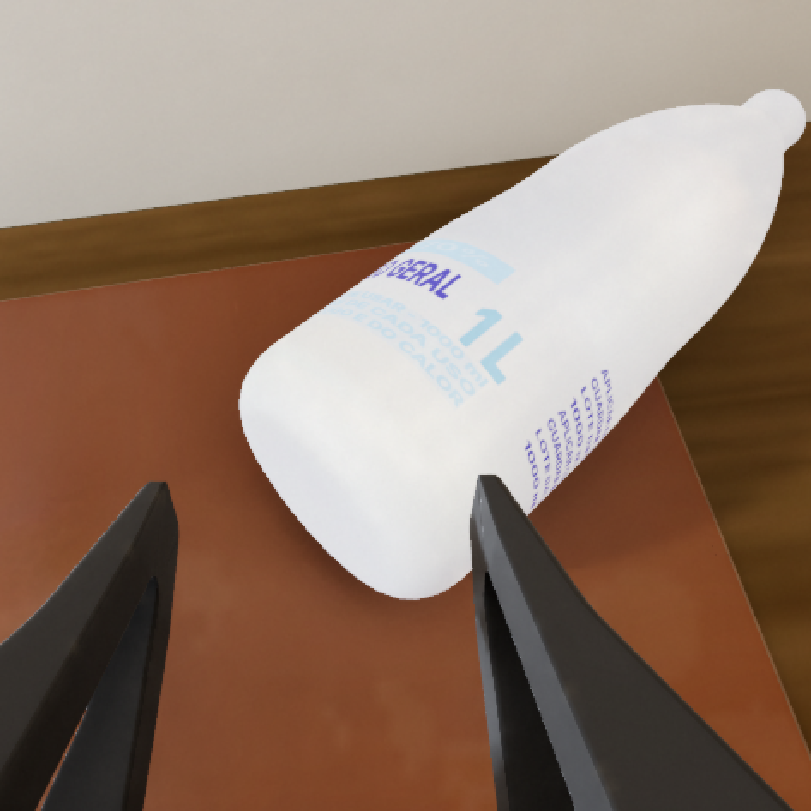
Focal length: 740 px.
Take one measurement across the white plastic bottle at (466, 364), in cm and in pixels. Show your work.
True span ~ 19.7 cm
Opposite edges: (302, 524), (733, 105)
Span in the image = sqrt((733 - 302)**2 + (524 - 105)**2) = 601 px
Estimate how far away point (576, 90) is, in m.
0.354
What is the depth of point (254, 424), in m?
0.208
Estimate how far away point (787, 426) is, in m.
0.258
